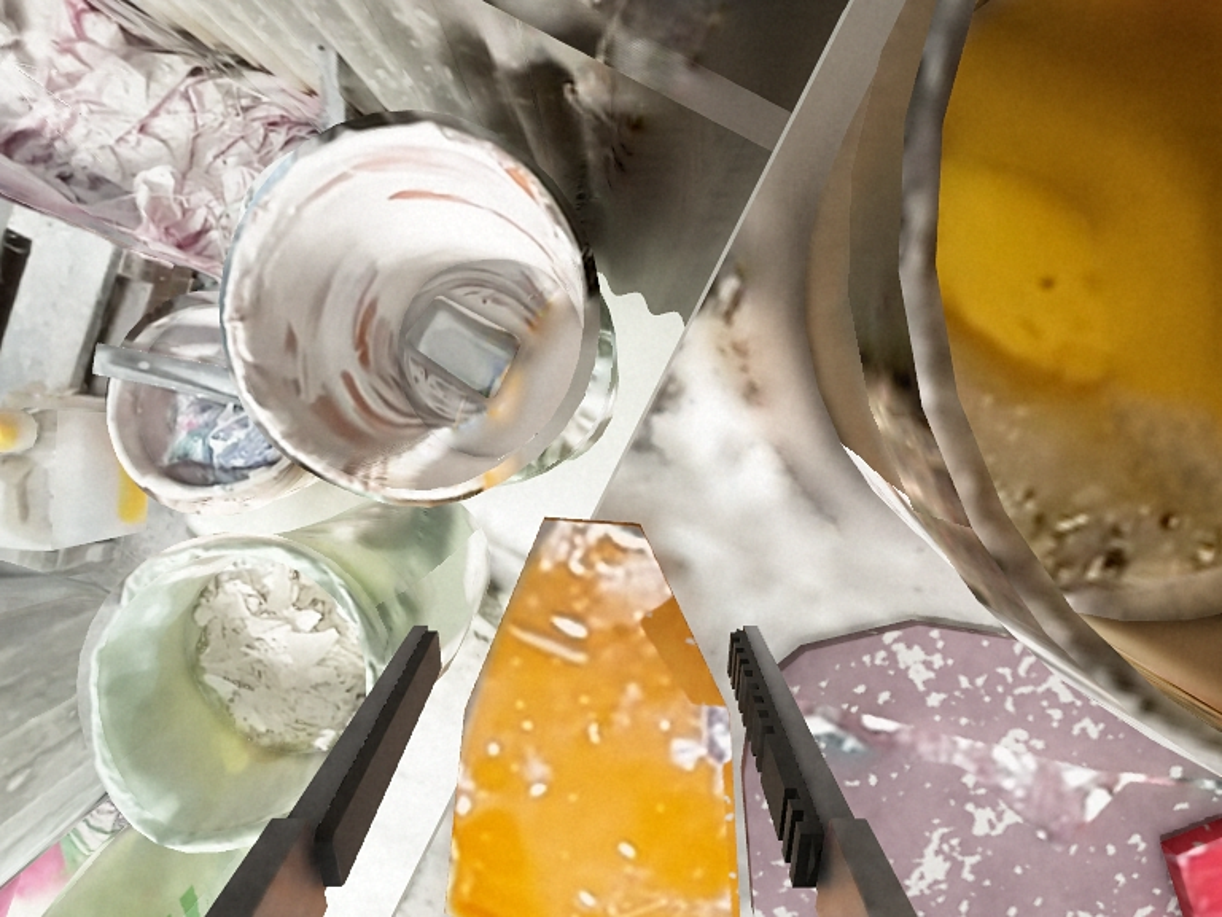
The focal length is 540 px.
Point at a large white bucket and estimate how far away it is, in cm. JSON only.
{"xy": [317, 379], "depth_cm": 45.1}
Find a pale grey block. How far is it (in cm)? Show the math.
Pixel: (454, 327)
Endpoints: (421, 313), (507, 370)
Span in pixels = √((507 − 421)² + (370 − 313)²) = 103 px
Physical span ≈ 11.0 cm
Depth = focal length × physical span / span in pixels = 540 × 11.0 / 103 = 57.7 cm
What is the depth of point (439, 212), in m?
0.484
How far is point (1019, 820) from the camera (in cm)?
15.6
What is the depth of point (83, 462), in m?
0.696
